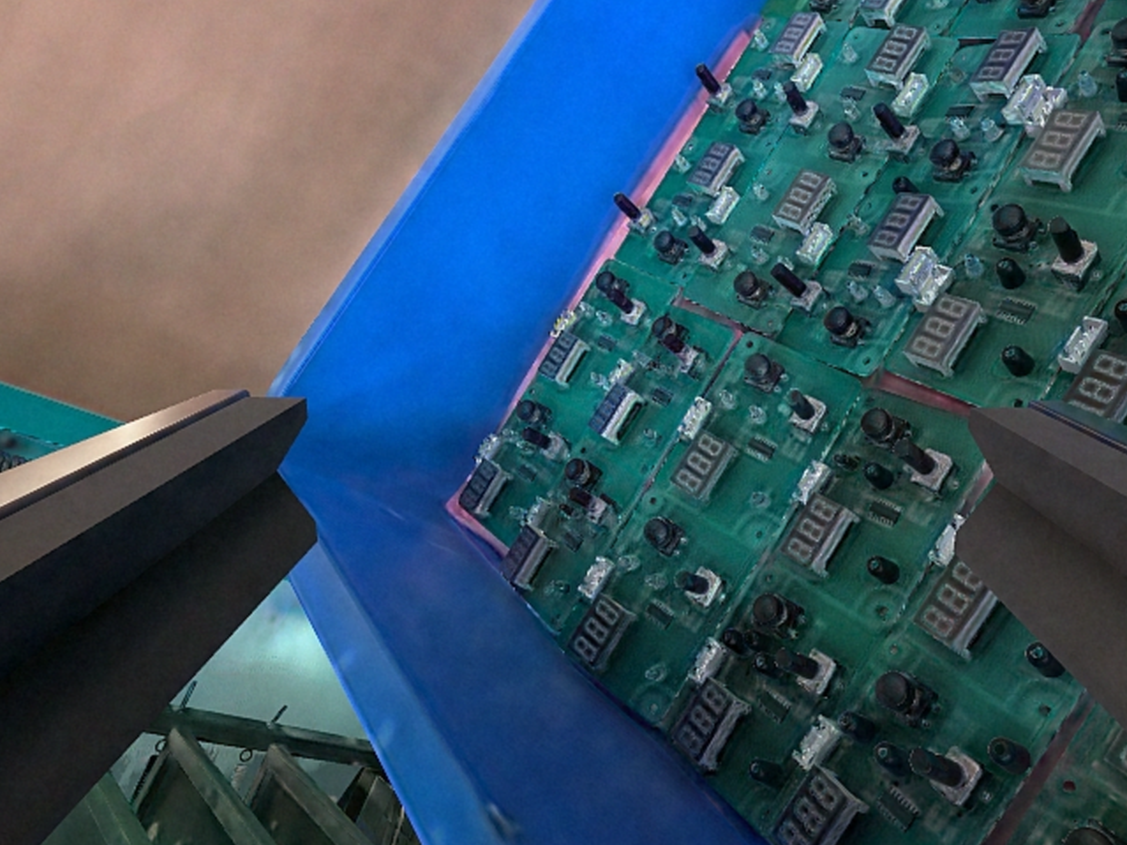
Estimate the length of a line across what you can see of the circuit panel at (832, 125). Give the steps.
Physical span ≈ 13.6 cm
Opposite edges: (712, 311), (898, 23)
Span in the image = sqrt((898 - 712)^2 + (311 - 23)^2) = 343 px
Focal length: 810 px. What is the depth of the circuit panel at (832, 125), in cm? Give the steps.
Distance = focal length * physical span / span in the image = 810 * 13.6 / 343 = 32.1 cm
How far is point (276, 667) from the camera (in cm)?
171.0
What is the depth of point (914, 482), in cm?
24.6
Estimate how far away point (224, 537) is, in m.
0.087
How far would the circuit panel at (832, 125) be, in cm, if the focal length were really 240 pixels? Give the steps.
Distance = focal length * physical span / span in the image = 240 * 13.6 / 343 = 9.5 cm
